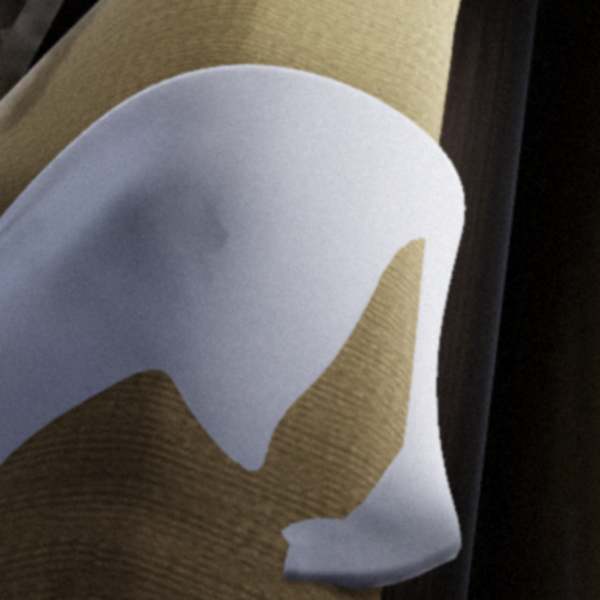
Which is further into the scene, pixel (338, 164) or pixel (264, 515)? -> pixel (338, 164)
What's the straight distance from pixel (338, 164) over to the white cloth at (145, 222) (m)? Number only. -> 0.085
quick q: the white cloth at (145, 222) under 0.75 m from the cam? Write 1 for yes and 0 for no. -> 1
